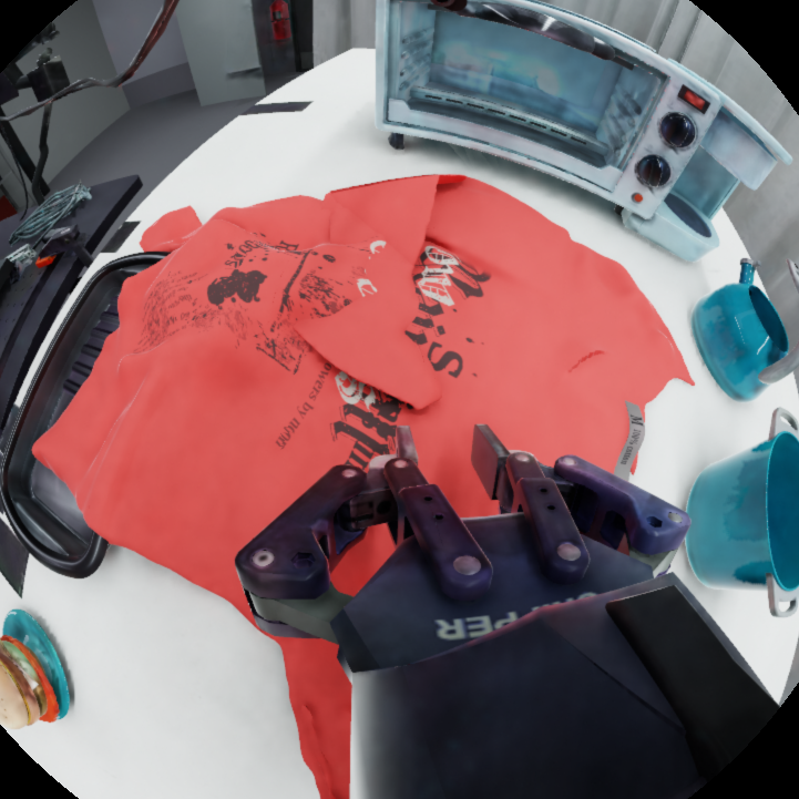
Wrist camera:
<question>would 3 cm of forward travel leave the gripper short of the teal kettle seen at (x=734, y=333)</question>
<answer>Yes</answer>
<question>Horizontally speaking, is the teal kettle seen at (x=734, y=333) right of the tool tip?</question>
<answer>Yes</answer>
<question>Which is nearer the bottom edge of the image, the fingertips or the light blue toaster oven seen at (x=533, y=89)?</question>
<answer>The fingertips</answer>
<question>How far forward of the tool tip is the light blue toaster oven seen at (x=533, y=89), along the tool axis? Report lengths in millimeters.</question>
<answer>119 mm</answer>
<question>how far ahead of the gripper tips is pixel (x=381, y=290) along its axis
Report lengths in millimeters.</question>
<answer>89 mm</answer>
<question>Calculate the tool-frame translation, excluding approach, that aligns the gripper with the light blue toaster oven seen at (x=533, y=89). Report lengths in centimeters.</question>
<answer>Right: 10.9 cm / up: 27.5 cm</answer>
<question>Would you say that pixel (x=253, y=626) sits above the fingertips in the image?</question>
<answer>No</answer>
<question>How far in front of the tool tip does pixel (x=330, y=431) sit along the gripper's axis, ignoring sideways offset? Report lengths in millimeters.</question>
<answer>34 mm</answer>
